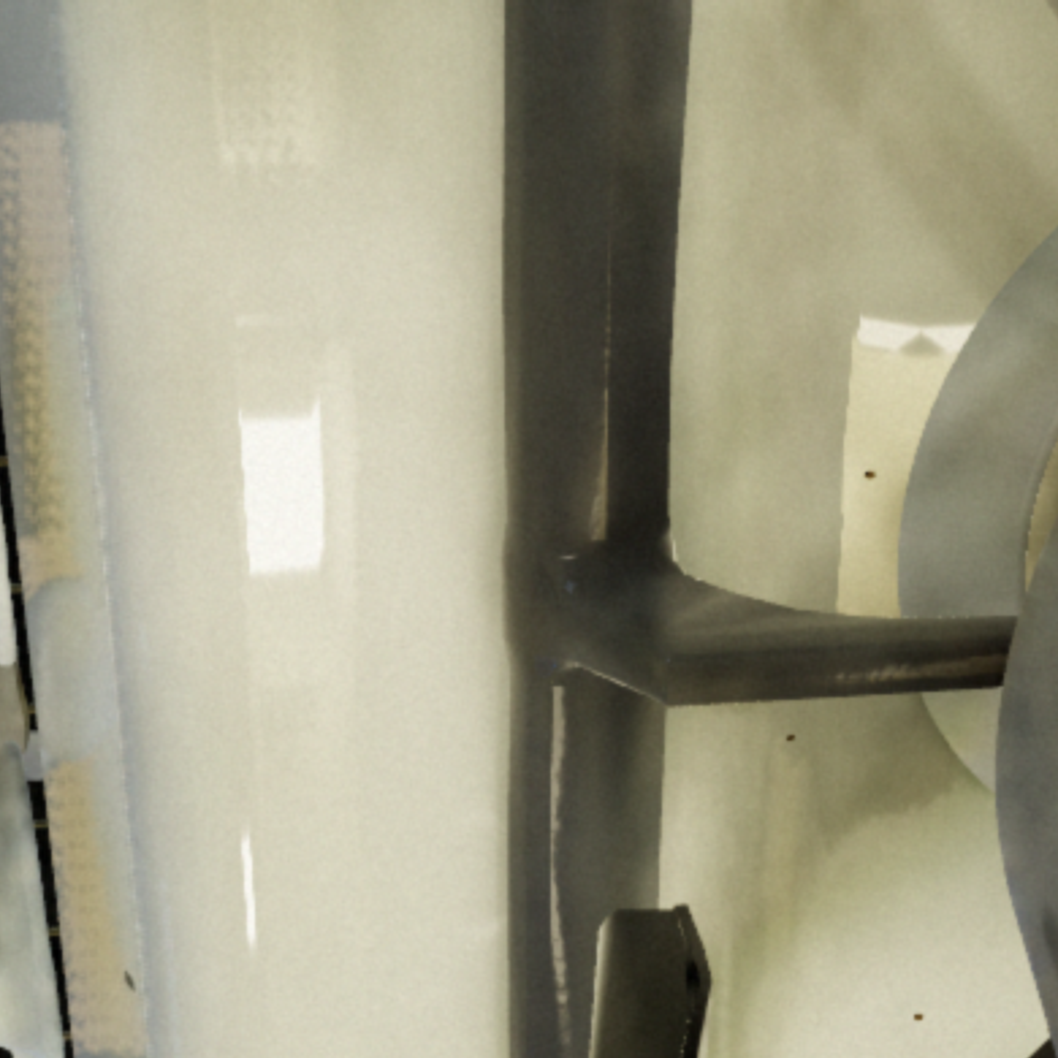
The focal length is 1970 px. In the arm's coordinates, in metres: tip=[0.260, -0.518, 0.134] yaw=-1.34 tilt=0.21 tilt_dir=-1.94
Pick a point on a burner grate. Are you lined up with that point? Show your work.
Burner grate: at (581, 457)
Where the gripper would land: (752, 580)
Error right in the picture ≈ -0.025 m
Error up in the picture ≈ 0.024 m
Picture right, in the arm's axes = (cos(yaw), sin(yaw)) = (cos(-1.34), sin(-1.34)) = (0.229, -0.973)
Picture up, in the arm's axes = (-sin(yaw), cos(yaw)) = (0.973, 0.229)
Move = error right * picture right + error up * picture up = -0.025 * (0.229, -0.973) + 0.024 * (0.973, 0.229) = (0.018, 0.030) m
Target = tip + move = (0.260, -0.518) + (0.018, 0.030) = (0.278, -0.488) m
Length of the move = sqrt(0.018^2 + 0.030^2) = 0.035 m
Lined up (within 0.02 m)? 0.035 >= 0.02, so no
